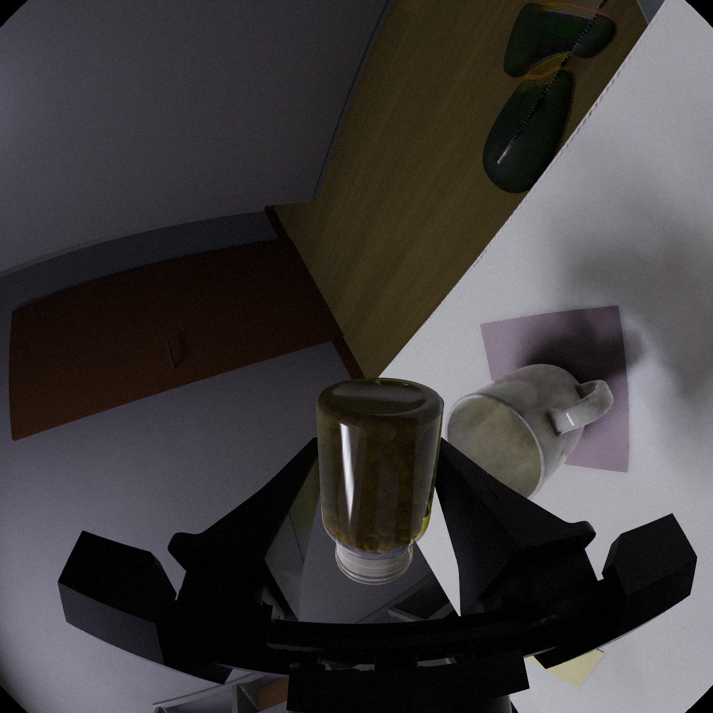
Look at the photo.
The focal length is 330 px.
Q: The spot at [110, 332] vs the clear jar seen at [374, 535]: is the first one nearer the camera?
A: no
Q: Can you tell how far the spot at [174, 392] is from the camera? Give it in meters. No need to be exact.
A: 1.52 meters
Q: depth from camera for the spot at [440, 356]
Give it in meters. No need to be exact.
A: 0.32 meters
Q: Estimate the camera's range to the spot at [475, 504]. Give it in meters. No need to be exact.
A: 0.09 meters
